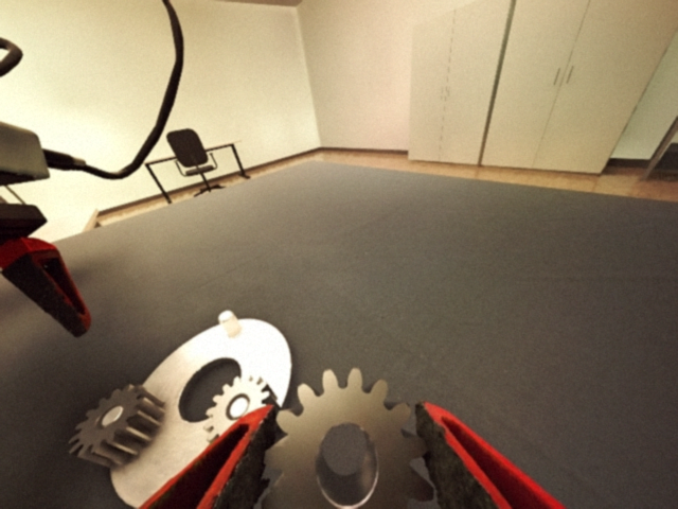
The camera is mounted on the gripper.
In this picture, how far from the camera is the planetary gear at x=128, y=432? Answer in a sentence.
=> The camera sees the planetary gear at x=128, y=432 at a depth of 5.7 inches.
distance camera the surface at x=7, y=299
Answer in a sentence.
=> The surface at x=7, y=299 lies at roughly 14.4 inches from the camera.
Please report the distance between the lens and the surface at x=311, y=340. Answer in a sentence.
=> The range from the camera to the surface at x=311, y=340 is 8.4 inches.
How far away from the viewer does the surface at x=591, y=439 sit? Answer in a sentence.
=> The distance between the lens and the surface at x=591, y=439 is 5.1 inches.
Give an estimate of the distance between the surface at x=343, y=249 and the planetary gear at x=128, y=432. Answer in a sentence.
=> The direct distance between the surface at x=343, y=249 and the planetary gear at x=128, y=432 works out to 10.8 inches.
I'd like to know which is nearer the camera: the surface at x=29, y=282 or the surface at x=343, y=249. Answer in a sentence.
=> In the depth comparison of the surface at x=29, y=282 and the surface at x=343, y=249, the closer one is the surface at x=29, y=282.
